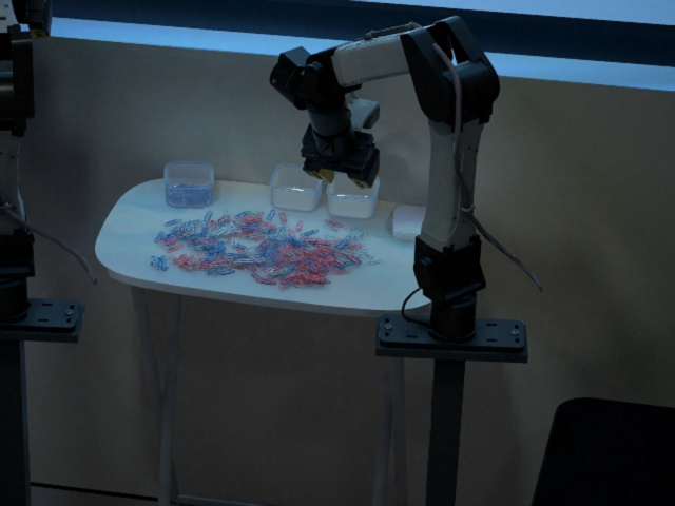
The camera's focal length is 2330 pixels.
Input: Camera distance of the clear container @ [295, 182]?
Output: ~11.8 feet
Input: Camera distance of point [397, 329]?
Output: ~10.6 feet
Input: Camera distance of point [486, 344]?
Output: ~10.5 feet
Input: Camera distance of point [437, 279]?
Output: ~10.3 feet
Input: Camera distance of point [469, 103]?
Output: ~9.9 feet
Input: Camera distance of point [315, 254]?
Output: ~11.2 feet
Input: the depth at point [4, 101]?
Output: ~9.8 feet
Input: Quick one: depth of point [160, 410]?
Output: ~12.1 feet
